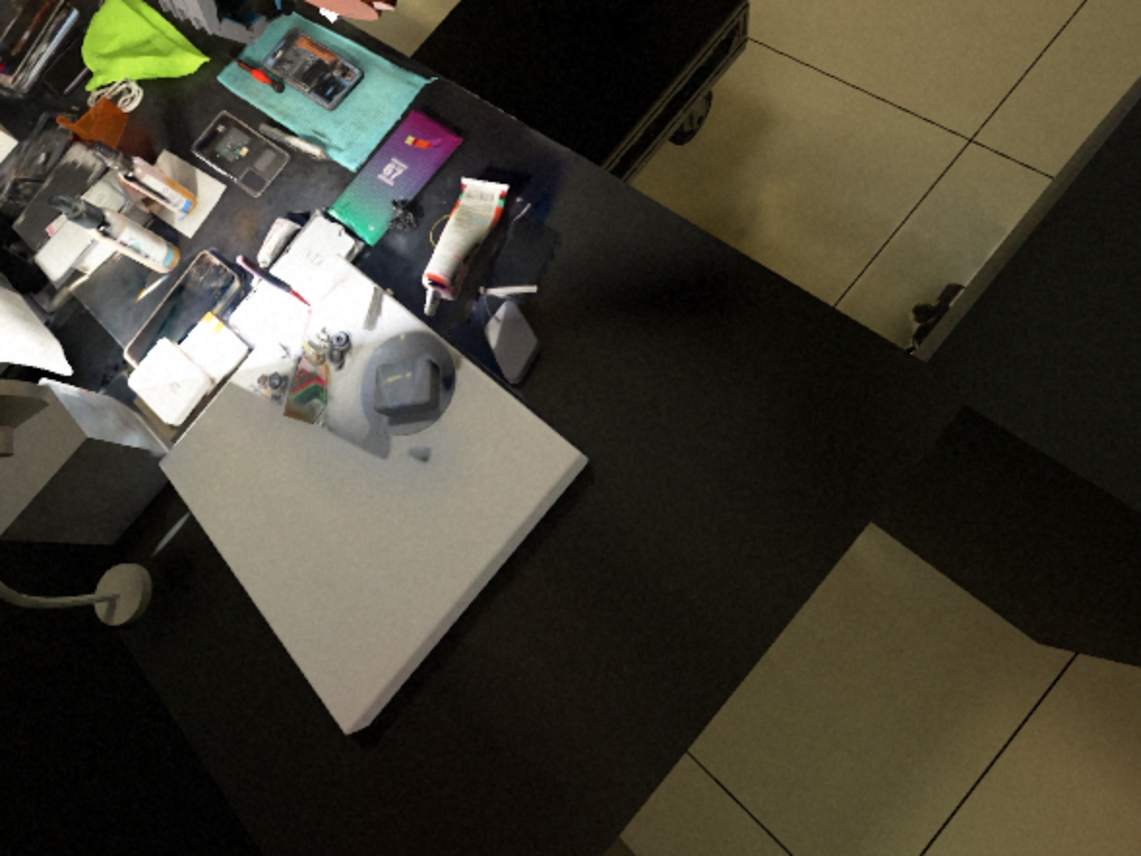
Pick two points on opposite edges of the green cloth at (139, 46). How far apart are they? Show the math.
Real span: about 13.4 cm
Endpoints: (104, 84), (165, 19)
Span in the image = sqrt((165 - 104)^2 + (84 - 19)^2) = 89 px
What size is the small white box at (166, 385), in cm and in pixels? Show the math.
Real span: about 7.0 cm
Endpoints: (148, 404), (192, 360)
Span in the image = sqrt((192 - 148)^2 + (404 - 360)^2) = 62 px
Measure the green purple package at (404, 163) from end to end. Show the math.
Real span: about 16.8 cm
Endpoints: (350, 228), (439, 122)
Span in the image = sqrt((439 - 350)^2 + (228 - 122)^2) = 138 px
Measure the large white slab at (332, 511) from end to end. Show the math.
Real span: about 31.8 cm
Endpoints: (255, 604), (463, 356)
Span in the image = sqrt((463 - 255)^2 + (604 - 356)^2) = 324 px
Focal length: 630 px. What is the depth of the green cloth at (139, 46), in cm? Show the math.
Distance = focal length * real span / span in the image = 630 * 13.4 / 89 = 94.9 cm
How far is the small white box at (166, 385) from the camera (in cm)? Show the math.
Distance = focal length * real span / span in the image = 630 * 7.0 / 62 = 71.1 cm
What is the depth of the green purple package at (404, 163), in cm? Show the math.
Distance = focal length * real span / span in the image = 630 * 16.8 / 138 = 76.7 cm
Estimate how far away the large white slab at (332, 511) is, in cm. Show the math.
Distance = focal length * real span / span in the image = 630 * 31.8 / 324 = 61.8 cm
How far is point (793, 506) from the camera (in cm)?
55.2
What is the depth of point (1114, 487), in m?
0.523
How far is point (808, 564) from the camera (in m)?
0.537
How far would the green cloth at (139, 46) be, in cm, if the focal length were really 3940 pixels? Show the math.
Distance = focal length * real span / span in the image = 3940 * 13.4 / 89 = 593.2 cm
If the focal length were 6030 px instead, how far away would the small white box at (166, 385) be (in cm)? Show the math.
Distance = focal length * real span / span in the image = 6030 * 7.0 / 62 = 680.8 cm
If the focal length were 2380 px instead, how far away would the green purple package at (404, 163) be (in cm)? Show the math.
Distance = focal length * real span / span in the image = 2380 * 16.8 / 138 = 289.7 cm
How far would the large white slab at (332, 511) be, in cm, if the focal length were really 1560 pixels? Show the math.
Distance = focal length * real span / span in the image = 1560 * 31.8 / 324 = 153.1 cm
